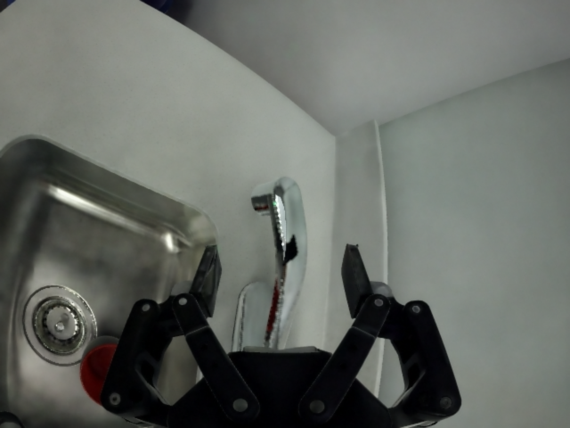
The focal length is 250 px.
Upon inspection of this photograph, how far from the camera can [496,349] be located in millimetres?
193

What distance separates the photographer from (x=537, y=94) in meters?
0.222

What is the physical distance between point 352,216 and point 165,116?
32.1cm

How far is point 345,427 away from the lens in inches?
2.48

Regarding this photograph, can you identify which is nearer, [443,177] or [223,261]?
[223,261]

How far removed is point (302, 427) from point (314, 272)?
1.060ft

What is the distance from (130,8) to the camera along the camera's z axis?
23.0cm

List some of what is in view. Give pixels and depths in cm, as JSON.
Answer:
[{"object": "faucet spout", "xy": [289, 286], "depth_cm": 16.0}, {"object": "sink strainer", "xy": [61, 319], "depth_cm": 24.8}]

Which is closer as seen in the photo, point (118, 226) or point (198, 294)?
point (198, 294)

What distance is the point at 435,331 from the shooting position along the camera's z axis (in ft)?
0.294

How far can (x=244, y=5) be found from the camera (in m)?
0.497

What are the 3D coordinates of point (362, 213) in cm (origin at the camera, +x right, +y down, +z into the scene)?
(12.8, -0.1, 40.3)

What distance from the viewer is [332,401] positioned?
0.219ft

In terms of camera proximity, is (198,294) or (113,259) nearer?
(198,294)

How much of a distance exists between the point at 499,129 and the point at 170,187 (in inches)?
17.99

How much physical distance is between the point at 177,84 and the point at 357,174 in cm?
32.9

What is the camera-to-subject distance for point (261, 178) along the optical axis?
34.6cm

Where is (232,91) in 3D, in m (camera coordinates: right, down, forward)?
(-0.077, -0.182, 0.341)
